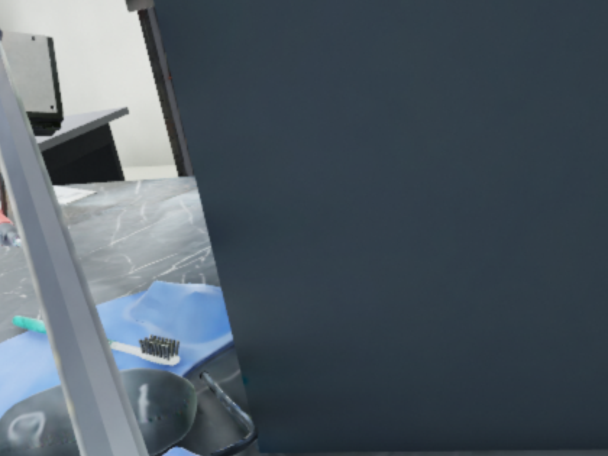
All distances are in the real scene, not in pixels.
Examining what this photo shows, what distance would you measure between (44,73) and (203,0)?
0.377 meters

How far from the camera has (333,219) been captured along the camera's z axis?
0.757 ft

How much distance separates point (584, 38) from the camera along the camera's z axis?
204mm

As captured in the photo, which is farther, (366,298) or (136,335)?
(136,335)

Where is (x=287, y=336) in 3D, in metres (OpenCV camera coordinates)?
(-0.007, 0.046, 0.250)

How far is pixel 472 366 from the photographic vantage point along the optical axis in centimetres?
24.7

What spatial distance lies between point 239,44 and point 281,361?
0.132 meters

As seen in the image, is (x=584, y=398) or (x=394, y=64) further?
(x=584, y=398)

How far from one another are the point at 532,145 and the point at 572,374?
9.4 centimetres

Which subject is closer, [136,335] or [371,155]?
[371,155]

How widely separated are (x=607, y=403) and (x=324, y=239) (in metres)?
0.128

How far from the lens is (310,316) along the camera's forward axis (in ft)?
0.807

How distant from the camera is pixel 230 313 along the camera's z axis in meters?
0.249

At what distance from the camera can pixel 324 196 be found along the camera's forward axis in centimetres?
22.8

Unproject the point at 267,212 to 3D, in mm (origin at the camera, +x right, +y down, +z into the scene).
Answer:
(-15, -6, 232)

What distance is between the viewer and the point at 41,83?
514 millimetres

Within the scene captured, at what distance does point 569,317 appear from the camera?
0.775 feet
